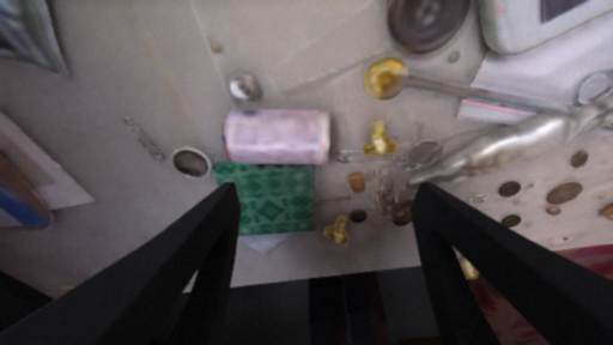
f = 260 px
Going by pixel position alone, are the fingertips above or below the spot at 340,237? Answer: Above.
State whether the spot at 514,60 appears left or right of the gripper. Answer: Right.
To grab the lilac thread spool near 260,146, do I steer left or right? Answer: Left.
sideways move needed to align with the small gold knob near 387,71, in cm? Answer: Right 2.9 centimetres.
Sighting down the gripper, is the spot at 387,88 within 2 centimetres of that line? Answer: No.
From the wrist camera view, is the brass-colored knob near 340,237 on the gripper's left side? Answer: No.
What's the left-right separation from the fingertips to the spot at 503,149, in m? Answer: Right 0.094 metres.
